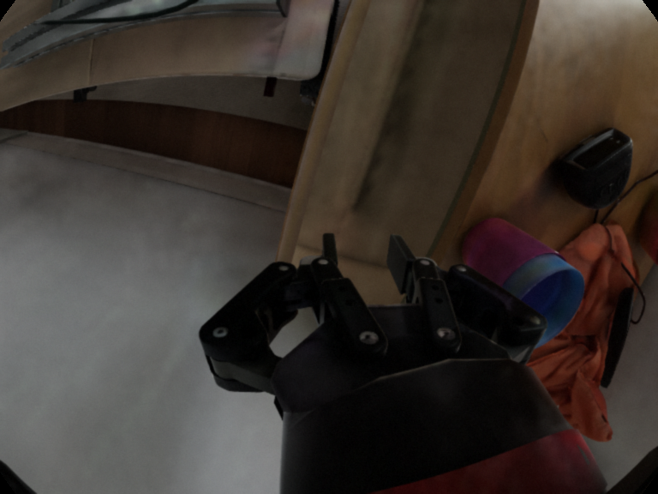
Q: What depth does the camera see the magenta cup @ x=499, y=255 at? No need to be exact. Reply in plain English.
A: The magenta cup @ x=499, y=255 has a depth from the camera of 17 cm.
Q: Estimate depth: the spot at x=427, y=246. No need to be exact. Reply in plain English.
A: The spot at x=427, y=246 sits 49 cm from the camera.
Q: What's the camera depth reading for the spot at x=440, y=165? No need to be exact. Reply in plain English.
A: From where the picture was taken, the spot at x=440, y=165 is about 42 cm away.
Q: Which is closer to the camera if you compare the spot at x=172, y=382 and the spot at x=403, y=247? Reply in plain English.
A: The nearer to the camera, of the spot at x=172, y=382 and the spot at x=403, y=247, is the spot at x=403, y=247.
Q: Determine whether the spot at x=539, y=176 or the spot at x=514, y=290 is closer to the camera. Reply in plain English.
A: Measured from the camera, the closer of the spot at x=539, y=176 and the spot at x=514, y=290 is the spot at x=514, y=290.
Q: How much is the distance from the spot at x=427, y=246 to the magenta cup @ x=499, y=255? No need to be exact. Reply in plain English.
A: In the real scene, the spot at x=427, y=246 and the magenta cup @ x=499, y=255 are separated by 32 cm, point to point.
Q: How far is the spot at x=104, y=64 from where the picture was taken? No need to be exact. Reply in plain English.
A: From where the picture was taken, the spot at x=104, y=64 is about 17 cm away.
